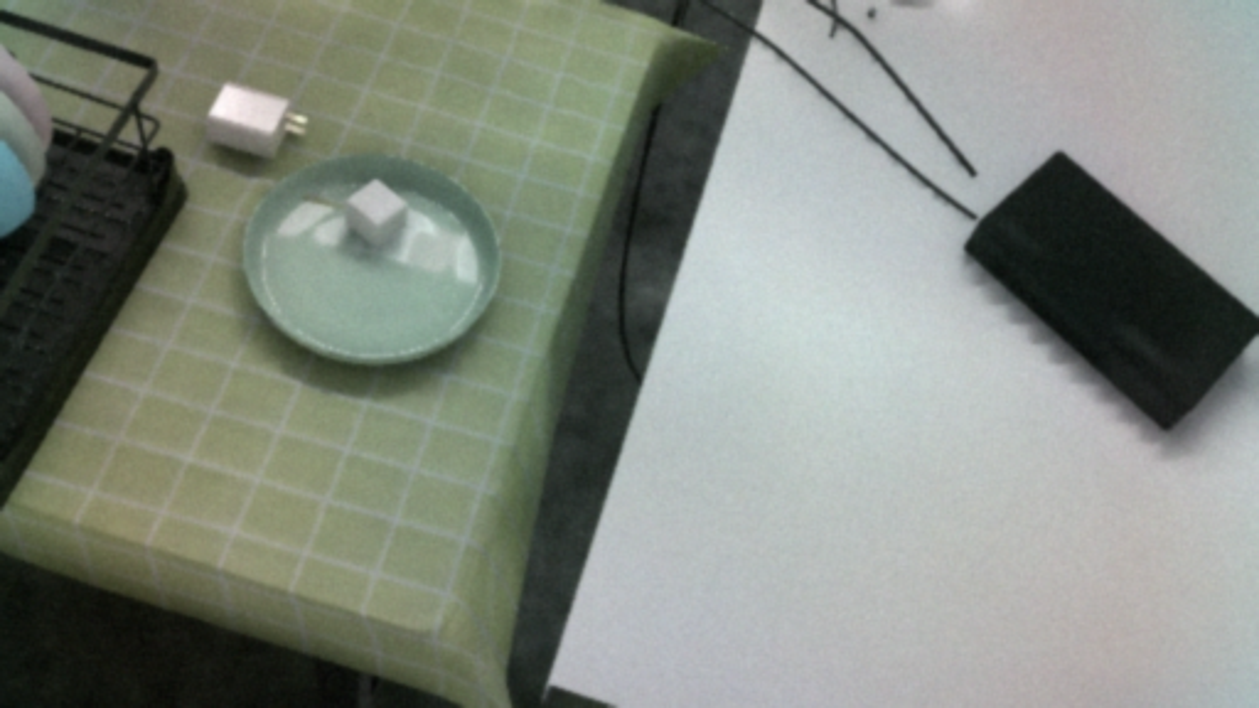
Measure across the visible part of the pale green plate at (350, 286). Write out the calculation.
True span ≈ 18.5 cm
Edge pixels: (244, 259), (501, 259)
Span in the image = 501 − 244 = 257 px
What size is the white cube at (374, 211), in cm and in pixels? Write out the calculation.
True span ≈ 4.1 cm
Edge pixels: (356, 193), (396, 233)
Span in the image = √((396 − 356)² + (233 − 193)²) = 57 px
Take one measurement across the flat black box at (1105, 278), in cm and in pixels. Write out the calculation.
True span ≈ 19.3 cm
Edge pixels: (1011, 194), (1218, 380)
Span in the image = √((1218 − 1011)² + (380 − 194)²) = 278 px
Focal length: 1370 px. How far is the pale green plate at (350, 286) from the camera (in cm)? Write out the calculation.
Depth = focal length × true span ÷ span in the image = 1370 × 18.5 ÷ 257 = 98.6 cm
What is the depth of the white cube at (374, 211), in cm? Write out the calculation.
Depth = focal length × true span ÷ span in the image = 1370 × 4.1 ÷ 57 = 98.5 cm
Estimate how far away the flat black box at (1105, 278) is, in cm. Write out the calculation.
Depth = focal length × true span ÷ span in the image = 1370 × 19.3 ÷ 278 = 95.1 cm
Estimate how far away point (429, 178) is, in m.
1.050
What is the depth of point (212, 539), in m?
0.878
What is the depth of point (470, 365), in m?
0.984
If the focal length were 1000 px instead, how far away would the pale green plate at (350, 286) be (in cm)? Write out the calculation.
Depth = focal length × true span ÷ span in the image = 1000 × 18.5 ÷ 257 = 72.0 cm
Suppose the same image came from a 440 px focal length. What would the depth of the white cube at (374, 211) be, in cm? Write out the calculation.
Depth = focal length × true span ÷ span in the image = 440 × 4.1 ÷ 57 = 31.6 cm
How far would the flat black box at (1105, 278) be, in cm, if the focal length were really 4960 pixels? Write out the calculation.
Depth = focal length × true span ÷ span in the image = 4960 × 19.3 ÷ 278 = 344.3 cm
